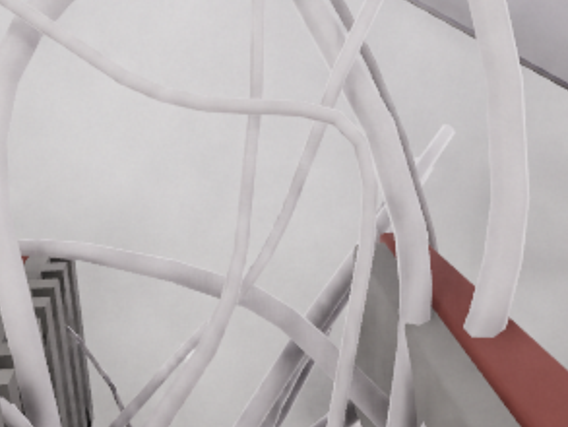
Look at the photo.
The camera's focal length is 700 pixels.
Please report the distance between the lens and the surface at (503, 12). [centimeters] 5.7
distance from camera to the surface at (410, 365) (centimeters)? 5.3
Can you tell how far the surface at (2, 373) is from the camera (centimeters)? 4.5
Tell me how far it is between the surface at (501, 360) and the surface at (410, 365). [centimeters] 0.7
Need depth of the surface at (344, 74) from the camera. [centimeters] 6.2
